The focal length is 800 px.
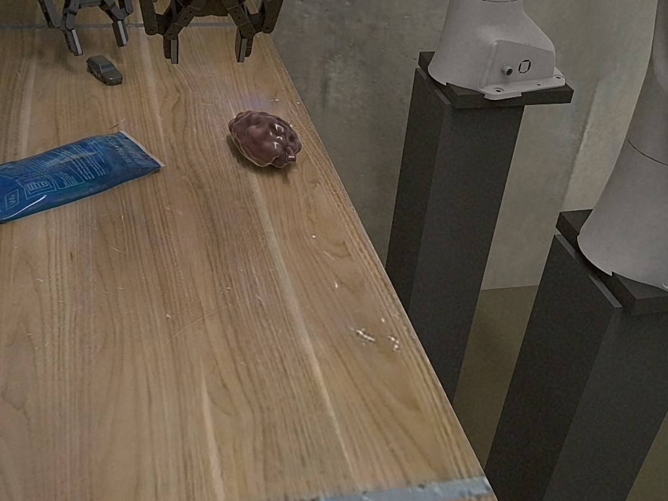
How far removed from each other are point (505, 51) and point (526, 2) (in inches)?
25.86

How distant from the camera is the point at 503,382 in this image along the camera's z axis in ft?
6.57

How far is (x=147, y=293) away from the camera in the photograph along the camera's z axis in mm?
821

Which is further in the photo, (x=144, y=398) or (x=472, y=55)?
(x=472, y=55)

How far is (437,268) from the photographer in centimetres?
145.8

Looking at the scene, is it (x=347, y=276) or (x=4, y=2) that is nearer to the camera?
(x=347, y=276)

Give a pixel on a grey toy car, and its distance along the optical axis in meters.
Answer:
(103, 72), 1.205 meters

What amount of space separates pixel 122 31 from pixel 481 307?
1340 mm

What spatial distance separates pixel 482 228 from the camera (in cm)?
143.0

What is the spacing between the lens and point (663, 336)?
0.92 m

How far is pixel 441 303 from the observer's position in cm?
151.5

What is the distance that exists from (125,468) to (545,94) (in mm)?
912

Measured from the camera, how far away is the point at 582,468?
1.04 m

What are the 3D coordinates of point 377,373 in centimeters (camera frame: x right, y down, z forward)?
(4.1, 11.6, 75.5)

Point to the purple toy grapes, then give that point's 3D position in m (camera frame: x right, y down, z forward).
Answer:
(263, 144), at (-0.089, -0.133, 1.003)

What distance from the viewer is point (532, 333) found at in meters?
1.05

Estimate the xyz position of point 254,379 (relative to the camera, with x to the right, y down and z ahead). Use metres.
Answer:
(-0.073, 0.119, 0.735)

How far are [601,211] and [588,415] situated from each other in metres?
0.26

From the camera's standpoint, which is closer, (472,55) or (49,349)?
(49,349)
